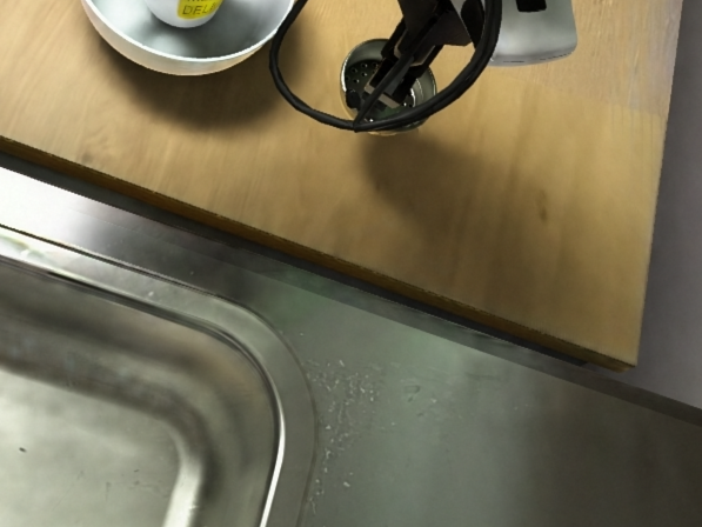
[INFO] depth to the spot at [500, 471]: 83cm
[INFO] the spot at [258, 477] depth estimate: 80cm
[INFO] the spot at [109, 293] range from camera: 78cm
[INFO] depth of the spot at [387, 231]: 86cm
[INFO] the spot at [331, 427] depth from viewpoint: 80cm
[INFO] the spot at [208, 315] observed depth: 80cm
